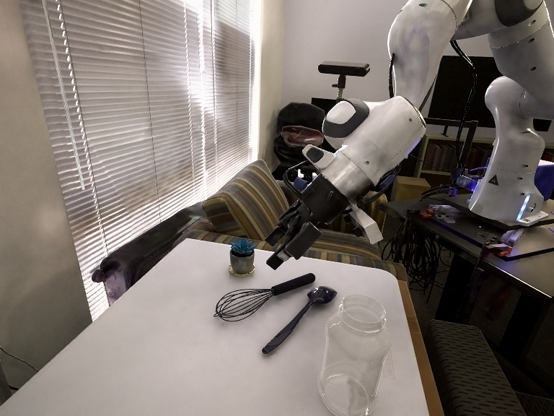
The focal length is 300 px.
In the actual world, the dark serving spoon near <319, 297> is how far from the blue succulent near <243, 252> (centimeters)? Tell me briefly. About 20.6 centimeters, straight-line.
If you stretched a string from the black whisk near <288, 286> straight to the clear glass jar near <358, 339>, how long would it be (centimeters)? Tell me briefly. Roughly 30.5 centimeters.
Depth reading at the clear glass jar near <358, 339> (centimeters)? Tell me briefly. Roughly 38.5 centimeters from the viewpoint.
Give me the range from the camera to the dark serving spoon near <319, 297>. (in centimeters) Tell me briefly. Estimated at 64.7 centimeters.
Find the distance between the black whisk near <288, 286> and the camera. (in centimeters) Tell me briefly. Around 68.0 centimeters.
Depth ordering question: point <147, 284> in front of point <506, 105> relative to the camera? Yes
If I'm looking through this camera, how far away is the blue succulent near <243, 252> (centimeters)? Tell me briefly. Close to 72.5 centimeters.
